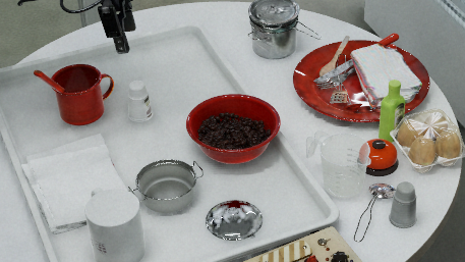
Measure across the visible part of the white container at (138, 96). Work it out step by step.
Actual span ≈ 8.0 cm
Endpoints: (138, 80), (140, 123)
Apparent span = √((140 − 138)² + (123 − 80)²) = 43 px
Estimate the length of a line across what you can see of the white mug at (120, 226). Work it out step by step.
Actual span ≈ 8.1 cm
Endpoints: (88, 231), (142, 224)
Apparent span = √((142 − 88)² + (231 − 224)²) = 54 px
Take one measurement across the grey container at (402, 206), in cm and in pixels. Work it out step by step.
Actual span ≈ 7.9 cm
Endpoints: (402, 181), (402, 228)
Apparent span = 228 − 181 = 47 px
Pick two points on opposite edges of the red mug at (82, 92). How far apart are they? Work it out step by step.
Actual span ≈ 11.3 cm
Endpoints: (82, 64), (82, 125)
Apparent span = 125 − 64 = 61 px
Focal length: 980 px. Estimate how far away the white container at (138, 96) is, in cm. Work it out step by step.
Distance from the camera = focal length × actual span ÷ apparent span = 980 × 8.0 ÷ 43 = 182.3 cm
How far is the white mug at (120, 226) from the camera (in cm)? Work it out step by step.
Distance from the camera = focal length × actual span ÷ apparent span = 980 × 8.1 ÷ 54 = 147.0 cm
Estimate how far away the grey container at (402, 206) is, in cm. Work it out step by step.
Distance from the camera = focal length × actual span ÷ apparent span = 980 × 7.9 ÷ 47 = 164.7 cm
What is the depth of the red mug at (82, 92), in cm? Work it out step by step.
Distance from the camera = focal length × actual span ÷ apparent span = 980 × 11.3 ÷ 61 = 181.5 cm
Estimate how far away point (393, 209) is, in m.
1.575
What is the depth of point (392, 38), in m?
1.935
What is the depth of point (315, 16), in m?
2.061
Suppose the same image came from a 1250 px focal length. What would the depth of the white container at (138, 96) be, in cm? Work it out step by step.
Distance from the camera = focal length × actual span ÷ apparent span = 1250 × 8.0 ÷ 43 = 232.6 cm
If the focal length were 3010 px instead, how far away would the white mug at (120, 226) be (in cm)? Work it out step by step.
Distance from the camera = focal length × actual span ÷ apparent span = 3010 × 8.1 ÷ 54 = 451.5 cm
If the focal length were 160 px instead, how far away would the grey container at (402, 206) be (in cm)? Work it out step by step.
Distance from the camera = focal length × actual span ÷ apparent span = 160 × 7.9 ÷ 47 = 26.9 cm
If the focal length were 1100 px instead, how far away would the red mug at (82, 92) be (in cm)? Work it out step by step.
Distance from the camera = focal length × actual span ÷ apparent span = 1100 × 11.3 ÷ 61 = 203.8 cm
